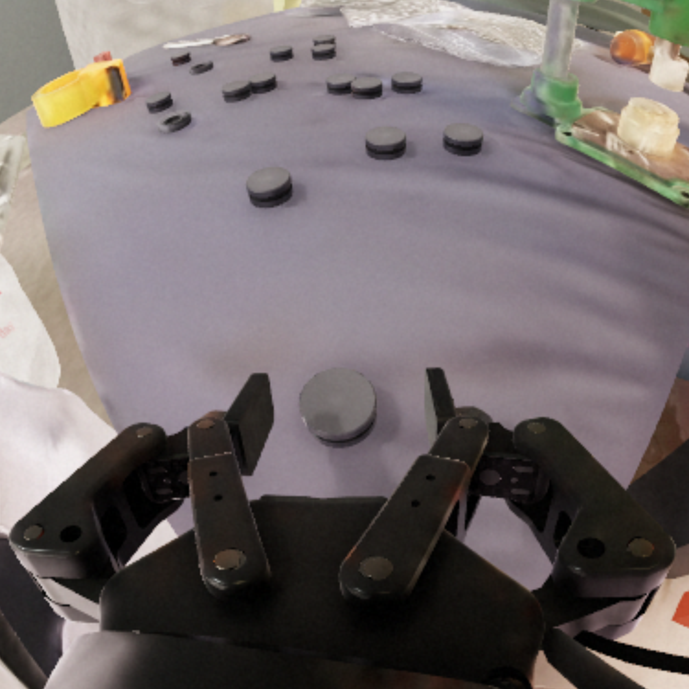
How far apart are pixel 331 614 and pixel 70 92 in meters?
0.69

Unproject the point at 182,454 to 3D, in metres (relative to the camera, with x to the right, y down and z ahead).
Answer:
(-0.046, 0.032, 0.118)

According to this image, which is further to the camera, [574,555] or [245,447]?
[245,447]

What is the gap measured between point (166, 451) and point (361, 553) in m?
0.07

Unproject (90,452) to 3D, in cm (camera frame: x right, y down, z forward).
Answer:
(-19.9, 9.0, 30.0)

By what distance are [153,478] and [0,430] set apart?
0.823 feet

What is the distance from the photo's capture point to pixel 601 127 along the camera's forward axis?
32.3 centimetres

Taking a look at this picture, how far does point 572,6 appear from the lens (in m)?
0.26

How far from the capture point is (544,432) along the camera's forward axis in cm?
10.4

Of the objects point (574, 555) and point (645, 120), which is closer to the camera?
point (574, 555)

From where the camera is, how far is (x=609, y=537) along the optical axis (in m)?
0.07

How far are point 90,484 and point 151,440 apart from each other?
0.02 m

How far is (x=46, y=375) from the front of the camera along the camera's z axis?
673 millimetres

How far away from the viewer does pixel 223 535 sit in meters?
0.08

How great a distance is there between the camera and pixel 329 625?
6.4 centimetres

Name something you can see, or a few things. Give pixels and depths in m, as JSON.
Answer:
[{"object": "orange tape dispenser", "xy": [85, 85], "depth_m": 0.474}, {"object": "dark grey disc", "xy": [348, 419], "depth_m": 0.183}, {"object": "green apparatus", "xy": [673, 8], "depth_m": 0.188}]

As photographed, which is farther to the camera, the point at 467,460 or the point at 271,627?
the point at 467,460

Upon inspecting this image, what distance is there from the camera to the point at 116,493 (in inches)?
3.95
